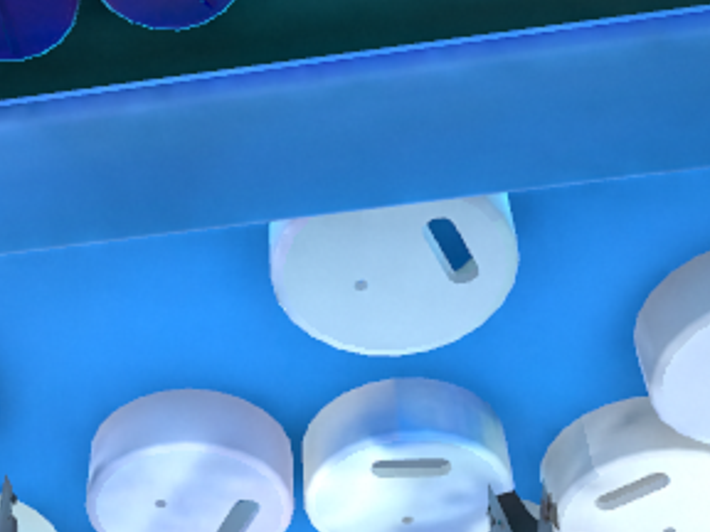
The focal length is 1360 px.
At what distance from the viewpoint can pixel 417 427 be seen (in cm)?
14.2

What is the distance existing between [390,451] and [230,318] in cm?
2.2

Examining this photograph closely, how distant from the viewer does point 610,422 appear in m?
0.15

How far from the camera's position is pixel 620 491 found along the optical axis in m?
0.15

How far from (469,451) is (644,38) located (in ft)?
0.21

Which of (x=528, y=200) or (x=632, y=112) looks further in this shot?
(x=528, y=200)

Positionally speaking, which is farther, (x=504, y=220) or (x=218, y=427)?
(x=218, y=427)

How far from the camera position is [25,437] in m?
0.15

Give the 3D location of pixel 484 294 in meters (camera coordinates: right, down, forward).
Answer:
(0.012, 0.003, 0.129)

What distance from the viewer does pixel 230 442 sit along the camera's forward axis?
0.468ft

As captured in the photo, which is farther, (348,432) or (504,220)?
(348,432)

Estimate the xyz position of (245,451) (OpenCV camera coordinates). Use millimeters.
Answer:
(-12, 20, 143)

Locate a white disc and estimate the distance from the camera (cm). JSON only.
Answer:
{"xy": [408, 432], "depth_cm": 14.2}

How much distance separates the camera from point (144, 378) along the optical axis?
0.15m

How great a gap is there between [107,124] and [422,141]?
21 millimetres

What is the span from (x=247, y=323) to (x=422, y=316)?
0.02 meters

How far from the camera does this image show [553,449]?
0.509ft

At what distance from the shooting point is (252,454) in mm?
143
